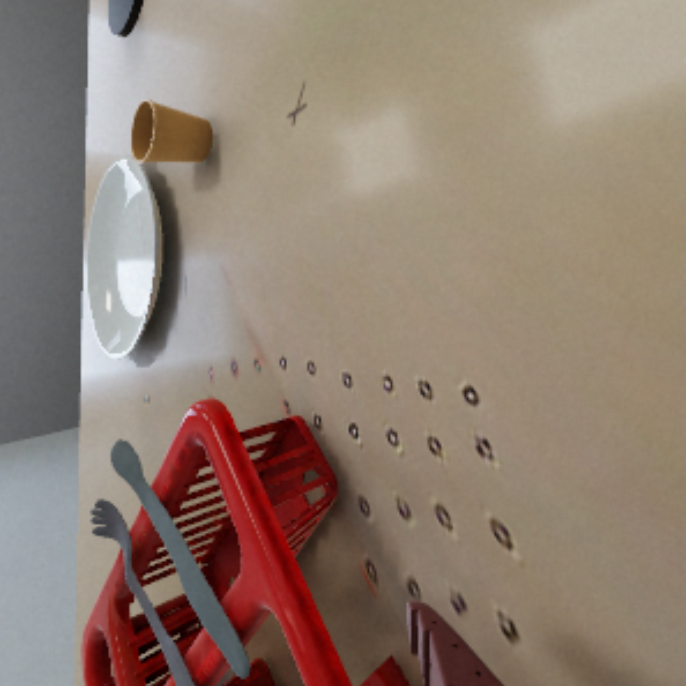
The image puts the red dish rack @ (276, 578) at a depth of 22.3 cm.
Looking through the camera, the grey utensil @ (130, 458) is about 31.6 cm away.
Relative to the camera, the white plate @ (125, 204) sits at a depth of 48.9 cm.
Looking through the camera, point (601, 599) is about 19.6 cm away.
